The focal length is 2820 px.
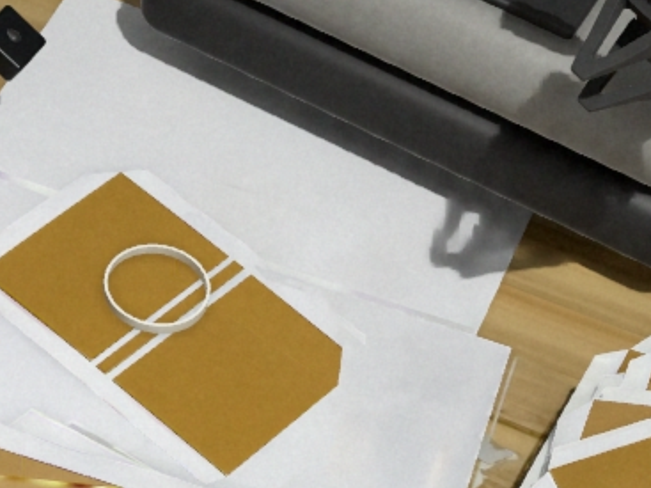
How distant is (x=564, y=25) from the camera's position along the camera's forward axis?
2.136 m

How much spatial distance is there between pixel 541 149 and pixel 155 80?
33.7cm

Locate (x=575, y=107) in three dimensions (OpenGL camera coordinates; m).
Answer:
(0.189, 0.103, -2.127)

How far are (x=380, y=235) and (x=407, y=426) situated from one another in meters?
0.190

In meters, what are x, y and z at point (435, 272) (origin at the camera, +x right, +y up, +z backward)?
(0.087, -0.022, -2.215)

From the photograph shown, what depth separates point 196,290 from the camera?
2.158 metres

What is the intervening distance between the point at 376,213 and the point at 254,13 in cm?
18.6

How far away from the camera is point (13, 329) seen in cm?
211.1

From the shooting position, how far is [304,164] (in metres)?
2.269

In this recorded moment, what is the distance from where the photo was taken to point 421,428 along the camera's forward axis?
211.0 cm

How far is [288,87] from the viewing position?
88.40 inches

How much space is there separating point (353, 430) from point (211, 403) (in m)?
0.108

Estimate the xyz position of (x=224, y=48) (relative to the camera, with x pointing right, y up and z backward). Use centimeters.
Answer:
(-8.1, 15.6, -225.0)

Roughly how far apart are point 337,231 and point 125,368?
0.228m

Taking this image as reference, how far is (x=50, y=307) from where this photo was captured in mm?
2123

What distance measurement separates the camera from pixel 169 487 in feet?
6.639

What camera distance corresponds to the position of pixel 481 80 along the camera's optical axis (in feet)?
7.057

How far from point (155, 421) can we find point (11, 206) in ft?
0.753
